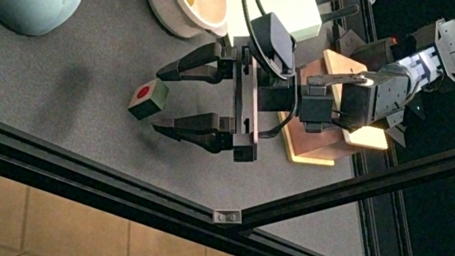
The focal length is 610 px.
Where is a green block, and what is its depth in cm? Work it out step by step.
Position in the image: (146, 94)
Edge pixels: (127, 110), (169, 89)
Span in the image = sqrt((169 - 127)**2 + (110 - 89)**2) = 47 px
Real span ~ 5.4 cm
Distance = focal length * real span / span in the image = 610 * 5.4 / 47 = 70.1 cm
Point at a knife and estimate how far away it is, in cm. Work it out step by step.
Position in the image: (335, 15)
Edge pixels: (321, 19), (359, 7)
Span in the image = sqrt((359 - 321)**2 + (19 - 7)**2) = 40 px
Real span ~ 5.7 cm
Distance = focal length * real span / span in the image = 610 * 5.7 / 40 = 86.9 cm
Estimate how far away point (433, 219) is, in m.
1.229
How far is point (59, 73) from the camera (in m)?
0.631
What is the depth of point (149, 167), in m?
0.700
